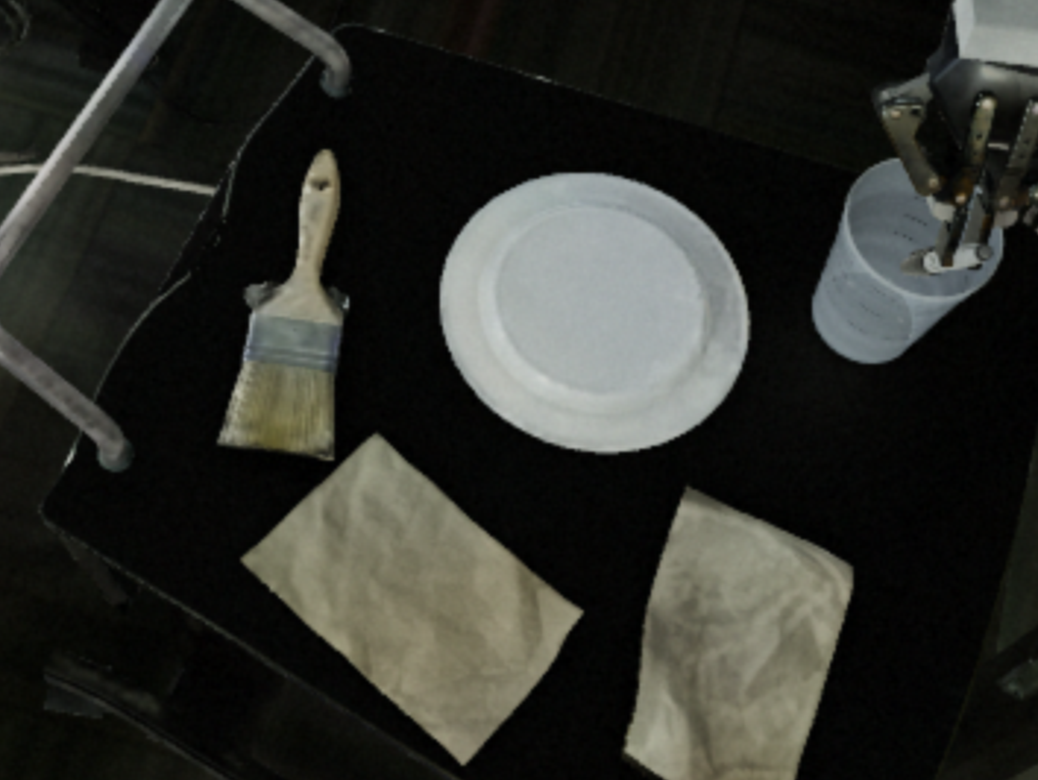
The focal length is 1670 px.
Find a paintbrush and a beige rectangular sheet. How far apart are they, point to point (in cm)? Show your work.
Paintbrush: at (271, 420), depth: about 94.9 cm
Beige rectangular sheet: at (752, 590), depth: about 94.1 cm
Difference in the image plane: about 28.8 cm
Depth difference = 94.9 - 94.1 = 0.8 cm
Straight-line distance = sqrt(difference in the image plane^2 + depth difference^2) = sqrt(28.8^2 + 0.8^2) = 28.8 cm
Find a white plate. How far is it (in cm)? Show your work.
Pixel: (543, 285)
Edges: (439, 312), (747, 312)
Span in the image = 747 - 439 = 308 px
True span: about 19.1 cm
Depth = focal length * true span / span in the image = 1670 * 19.1 / 308 = 103.6 cm
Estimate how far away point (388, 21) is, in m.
1.960
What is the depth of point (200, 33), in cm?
191.8
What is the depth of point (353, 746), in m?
1.567
